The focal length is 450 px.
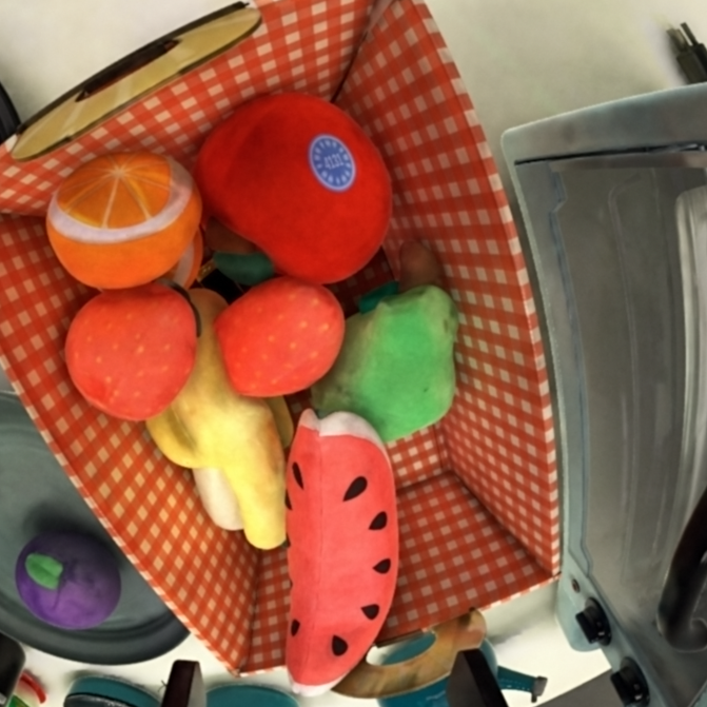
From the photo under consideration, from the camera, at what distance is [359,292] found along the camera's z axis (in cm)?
22.8

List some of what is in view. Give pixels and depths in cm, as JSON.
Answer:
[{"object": "plush strawberry", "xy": [269, 335], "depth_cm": 16.1}, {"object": "plush fruit toy", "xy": [294, 156], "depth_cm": 13.3}, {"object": "watermelon toy", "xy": [340, 613], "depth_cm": 16.9}]

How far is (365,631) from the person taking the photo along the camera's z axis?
17.4 centimetres

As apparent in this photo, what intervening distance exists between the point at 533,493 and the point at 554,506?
0.039ft

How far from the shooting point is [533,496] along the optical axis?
18.6cm

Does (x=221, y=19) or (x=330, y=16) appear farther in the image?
(x=330, y=16)

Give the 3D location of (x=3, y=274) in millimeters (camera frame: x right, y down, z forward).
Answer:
(-127, -32, 129)

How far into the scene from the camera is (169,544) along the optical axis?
0.585ft

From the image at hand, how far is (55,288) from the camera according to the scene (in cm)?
15.6

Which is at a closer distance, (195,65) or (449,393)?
(195,65)

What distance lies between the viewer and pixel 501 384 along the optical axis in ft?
0.584

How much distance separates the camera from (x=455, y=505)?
246mm

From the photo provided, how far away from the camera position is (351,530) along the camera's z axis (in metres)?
0.172

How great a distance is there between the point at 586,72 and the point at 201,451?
30.4 centimetres

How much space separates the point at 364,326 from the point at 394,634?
150 millimetres

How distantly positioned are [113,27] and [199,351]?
0.185 metres

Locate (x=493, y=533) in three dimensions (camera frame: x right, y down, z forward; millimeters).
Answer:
(79, 96, 224)

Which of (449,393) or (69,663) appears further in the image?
(69,663)
